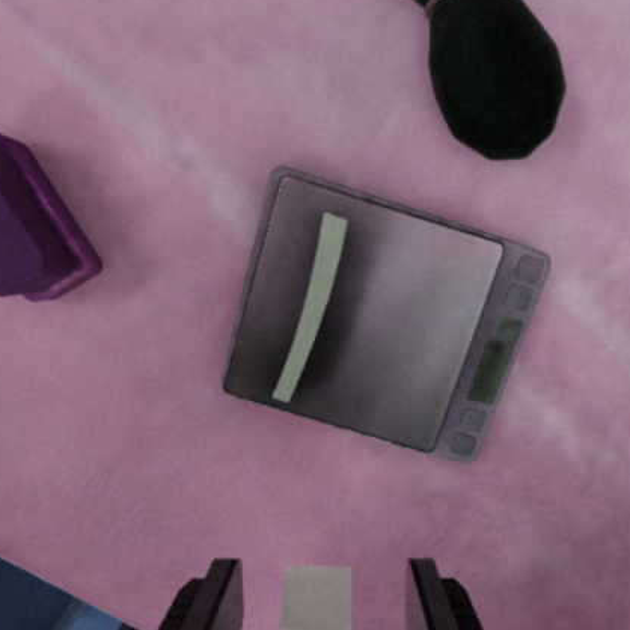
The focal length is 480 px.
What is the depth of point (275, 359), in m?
0.212
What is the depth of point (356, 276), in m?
0.204
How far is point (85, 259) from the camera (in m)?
0.203
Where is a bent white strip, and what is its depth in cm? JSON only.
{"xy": [329, 587], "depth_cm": 13.0}
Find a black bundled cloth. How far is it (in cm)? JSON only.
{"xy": [492, 107], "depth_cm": 17.3}
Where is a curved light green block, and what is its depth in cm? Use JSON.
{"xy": [321, 266], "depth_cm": 18.4}
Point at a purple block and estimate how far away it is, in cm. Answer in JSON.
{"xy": [18, 217], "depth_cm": 17.8}
